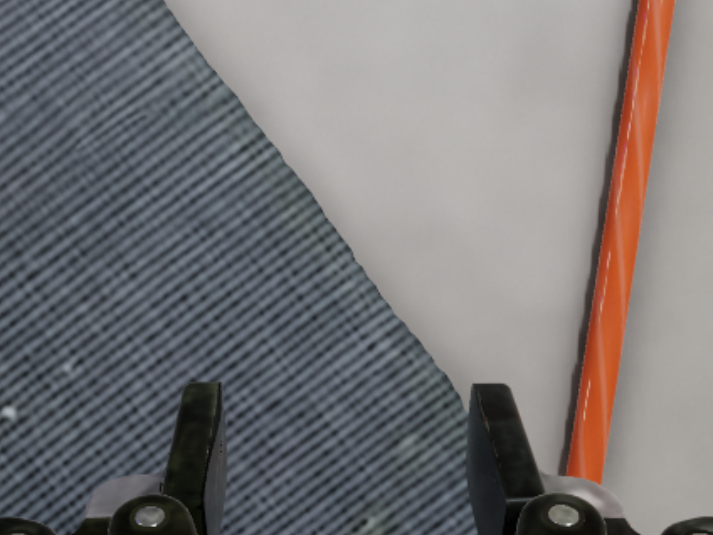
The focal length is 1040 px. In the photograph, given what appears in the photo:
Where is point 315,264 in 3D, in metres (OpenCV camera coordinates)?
(-0.010, -0.001, 0.253)

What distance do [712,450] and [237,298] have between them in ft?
0.411

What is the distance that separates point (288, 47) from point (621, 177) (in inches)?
3.44

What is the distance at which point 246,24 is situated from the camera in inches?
10.04

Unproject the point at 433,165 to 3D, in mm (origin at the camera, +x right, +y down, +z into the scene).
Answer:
(19, -25, 259)

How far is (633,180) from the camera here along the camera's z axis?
0.254 m

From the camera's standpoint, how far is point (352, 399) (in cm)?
25.3

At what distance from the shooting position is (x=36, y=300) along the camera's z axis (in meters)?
0.246

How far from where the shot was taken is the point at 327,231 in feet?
0.830

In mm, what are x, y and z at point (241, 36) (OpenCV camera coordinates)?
(-28, -57, 255)

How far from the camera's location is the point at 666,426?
26.3 centimetres

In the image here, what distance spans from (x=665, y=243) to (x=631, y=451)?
0.174 feet

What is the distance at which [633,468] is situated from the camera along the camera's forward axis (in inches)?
10.33

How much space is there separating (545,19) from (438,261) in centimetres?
6.6

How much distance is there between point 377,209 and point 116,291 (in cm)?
6.7

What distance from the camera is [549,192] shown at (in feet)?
0.858

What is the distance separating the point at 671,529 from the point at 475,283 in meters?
0.117

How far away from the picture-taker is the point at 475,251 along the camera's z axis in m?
0.259
